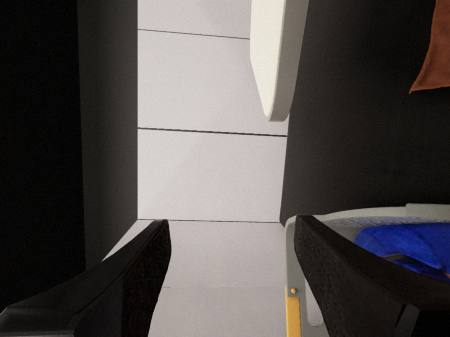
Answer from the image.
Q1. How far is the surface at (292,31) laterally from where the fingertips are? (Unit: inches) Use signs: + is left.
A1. -1.6

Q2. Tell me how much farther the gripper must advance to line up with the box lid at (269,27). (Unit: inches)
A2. 5.1

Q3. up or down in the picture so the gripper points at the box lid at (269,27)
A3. up

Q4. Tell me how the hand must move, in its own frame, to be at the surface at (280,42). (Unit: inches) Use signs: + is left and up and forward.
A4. (-1.4, +3.9, +3.1)

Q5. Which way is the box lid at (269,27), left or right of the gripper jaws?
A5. right

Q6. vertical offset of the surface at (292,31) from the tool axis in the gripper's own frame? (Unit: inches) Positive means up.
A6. +4.1

